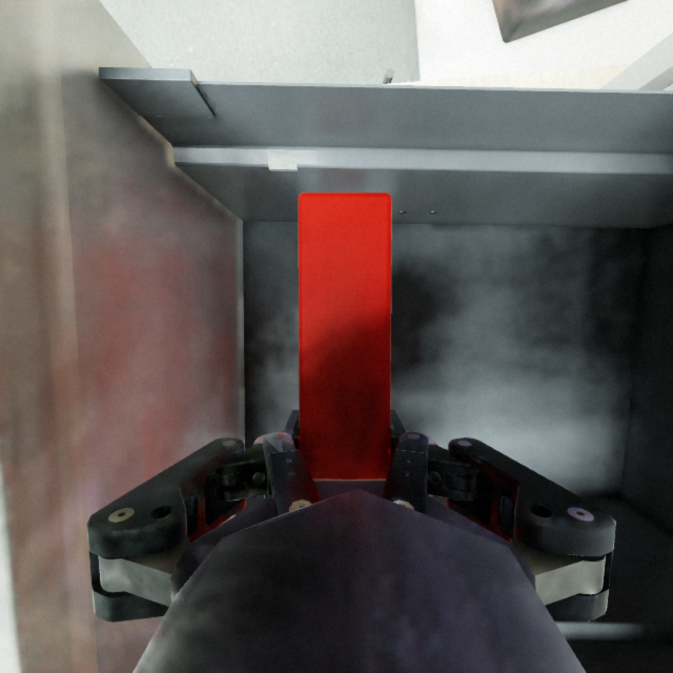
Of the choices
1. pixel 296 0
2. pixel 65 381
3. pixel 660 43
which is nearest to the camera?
pixel 65 381

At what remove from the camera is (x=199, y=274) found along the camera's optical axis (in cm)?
25.9

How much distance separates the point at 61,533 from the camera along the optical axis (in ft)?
0.425

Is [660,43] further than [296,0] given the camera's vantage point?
No

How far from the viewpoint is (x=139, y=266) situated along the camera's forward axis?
0.179m

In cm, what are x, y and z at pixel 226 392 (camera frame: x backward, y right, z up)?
(-33.0, -10.1, -5.2)

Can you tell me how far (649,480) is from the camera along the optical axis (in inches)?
14.53

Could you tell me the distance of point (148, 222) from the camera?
18.8 centimetres

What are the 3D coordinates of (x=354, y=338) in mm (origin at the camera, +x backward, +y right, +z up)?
(-161, 8, -1)

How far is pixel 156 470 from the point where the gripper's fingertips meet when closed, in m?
0.107

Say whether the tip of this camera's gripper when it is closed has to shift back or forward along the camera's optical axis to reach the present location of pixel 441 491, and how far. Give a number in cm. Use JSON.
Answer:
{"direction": "back", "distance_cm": 5.4}

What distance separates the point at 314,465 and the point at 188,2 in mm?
1660

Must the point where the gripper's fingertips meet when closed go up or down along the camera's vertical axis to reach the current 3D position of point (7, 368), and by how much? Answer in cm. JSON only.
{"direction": "up", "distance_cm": 3.9}

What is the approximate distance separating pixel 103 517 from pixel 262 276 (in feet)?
1.002

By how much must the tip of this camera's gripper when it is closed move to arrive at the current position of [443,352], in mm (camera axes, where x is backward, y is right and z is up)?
(-194, 111, 31)

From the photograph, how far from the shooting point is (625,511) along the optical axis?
38.0 cm

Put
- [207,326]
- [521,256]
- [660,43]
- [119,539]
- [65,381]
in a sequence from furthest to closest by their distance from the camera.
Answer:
[521,256] > [207,326] > [660,43] > [65,381] > [119,539]

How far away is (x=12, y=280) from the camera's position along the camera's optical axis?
10.8 centimetres

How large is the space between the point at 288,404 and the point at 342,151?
0.263 m

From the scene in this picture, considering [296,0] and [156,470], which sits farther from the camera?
[296,0]

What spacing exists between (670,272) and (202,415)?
44.9cm

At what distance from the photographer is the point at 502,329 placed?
38.5cm

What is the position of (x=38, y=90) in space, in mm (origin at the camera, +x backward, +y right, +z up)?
(-117, -97, 80)

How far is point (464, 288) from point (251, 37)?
135.6cm

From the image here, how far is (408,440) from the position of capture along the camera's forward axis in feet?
0.468

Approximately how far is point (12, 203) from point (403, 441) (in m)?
0.152

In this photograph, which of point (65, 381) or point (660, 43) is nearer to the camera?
point (65, 381)
